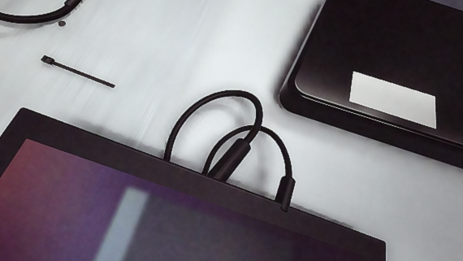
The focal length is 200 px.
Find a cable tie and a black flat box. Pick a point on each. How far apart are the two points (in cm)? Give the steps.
Cable tie: pixel (51, 59), depth: about 14.3 cm
Black flat box: pixel (443, 110), depth: about 12.5 cm
Difference in the image plane: about 25.7 cm
Depth difference = 14.3 - 12.5 = 1.8 cm
Straight-line distance = sqrt(difference in the image plane^2 + depth difference^2) = sqrt(25.7^2 + 1.8^2) = 25.8 cm
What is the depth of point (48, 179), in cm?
7.2
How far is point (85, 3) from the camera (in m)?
0.166
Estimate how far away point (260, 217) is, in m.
0.089
